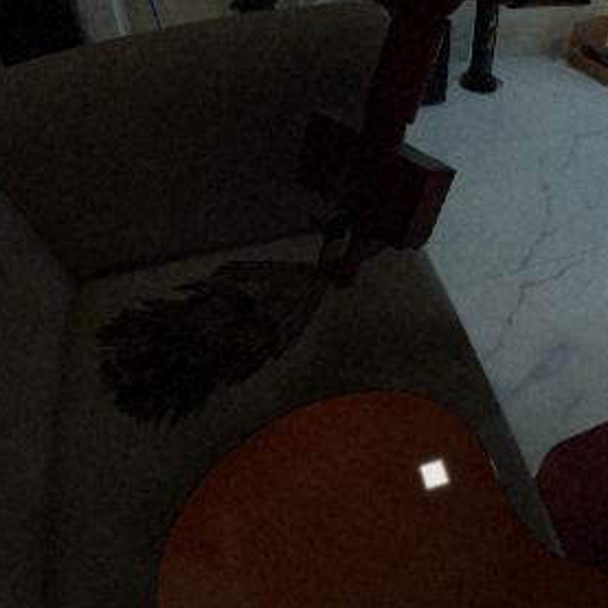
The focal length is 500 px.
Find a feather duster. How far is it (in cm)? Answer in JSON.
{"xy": [253, 304], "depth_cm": 39.4}
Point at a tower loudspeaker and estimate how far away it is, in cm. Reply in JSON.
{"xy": [483, 31], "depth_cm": 188.7}
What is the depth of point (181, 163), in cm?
69.6
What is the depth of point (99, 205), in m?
0.705
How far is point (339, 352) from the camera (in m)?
0.671
